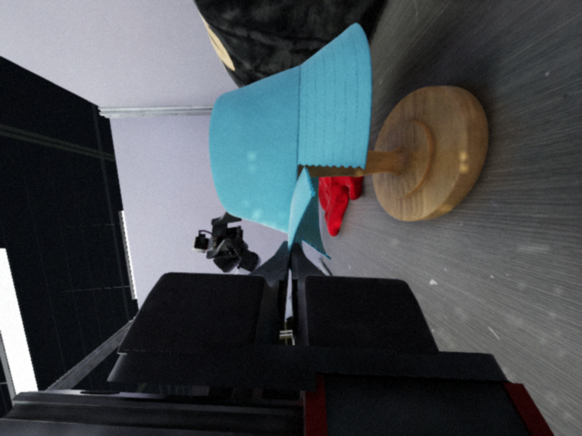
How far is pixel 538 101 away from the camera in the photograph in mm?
121

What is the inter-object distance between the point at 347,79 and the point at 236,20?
319 mm

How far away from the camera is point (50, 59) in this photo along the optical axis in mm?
500

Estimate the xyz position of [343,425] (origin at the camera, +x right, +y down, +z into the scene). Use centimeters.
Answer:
(0.7, 2.7, 2.3)

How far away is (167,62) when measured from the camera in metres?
0.534

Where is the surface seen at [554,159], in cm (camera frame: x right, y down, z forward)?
(17.4, -3.9, 11.6)

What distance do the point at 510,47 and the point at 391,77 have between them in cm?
16.2

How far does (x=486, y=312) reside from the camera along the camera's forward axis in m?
0.161

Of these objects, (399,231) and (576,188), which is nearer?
(576,188)

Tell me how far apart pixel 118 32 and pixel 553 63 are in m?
0.767

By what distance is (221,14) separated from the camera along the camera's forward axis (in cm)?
28.2

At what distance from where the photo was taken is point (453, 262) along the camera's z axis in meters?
0.189

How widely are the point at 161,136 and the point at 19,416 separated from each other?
1.037 m

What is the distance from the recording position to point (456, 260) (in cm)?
18.6

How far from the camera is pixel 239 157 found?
0.145 metres

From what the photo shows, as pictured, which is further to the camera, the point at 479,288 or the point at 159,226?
the point at 159,226

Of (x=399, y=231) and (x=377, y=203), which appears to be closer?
(x=399, y=231)
